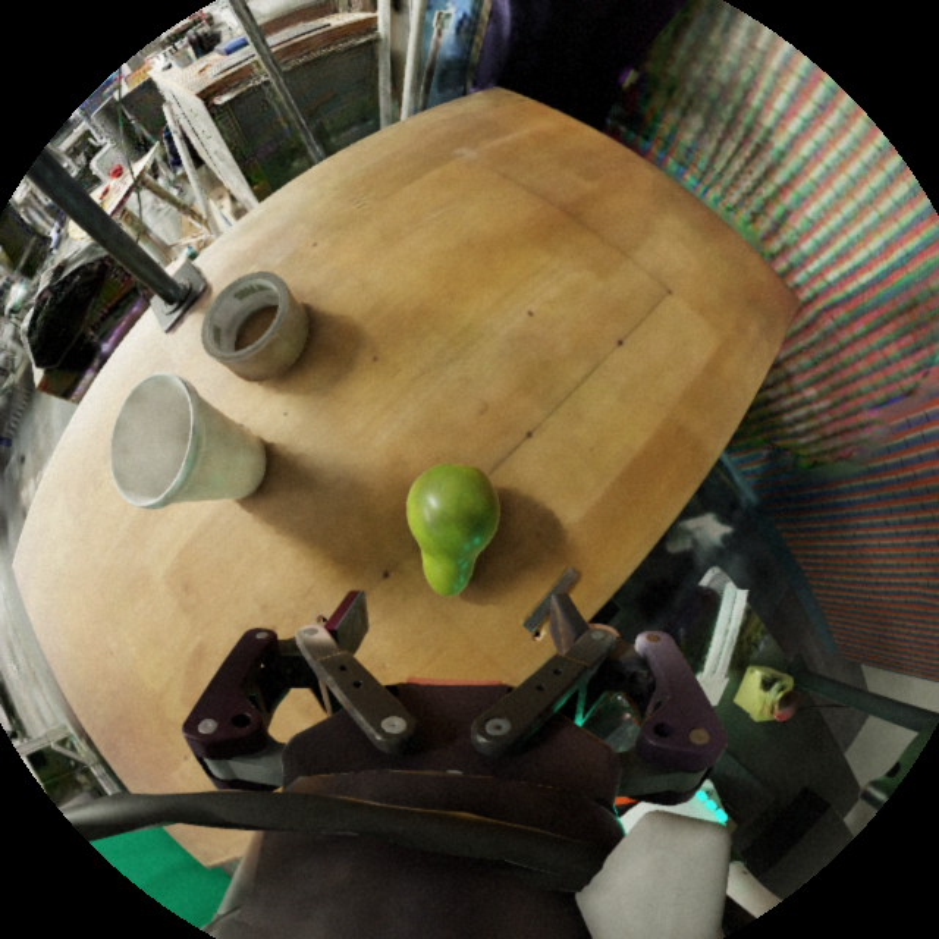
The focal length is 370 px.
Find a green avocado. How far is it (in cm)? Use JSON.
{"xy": [467, 514], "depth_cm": 22.2}
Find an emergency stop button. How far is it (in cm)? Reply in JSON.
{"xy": [760, 693], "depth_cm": 29.5}
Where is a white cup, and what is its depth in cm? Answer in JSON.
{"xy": [154, 440], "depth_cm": 20.8}
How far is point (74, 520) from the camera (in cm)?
27.3
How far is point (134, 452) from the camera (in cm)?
18.8
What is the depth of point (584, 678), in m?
0.091
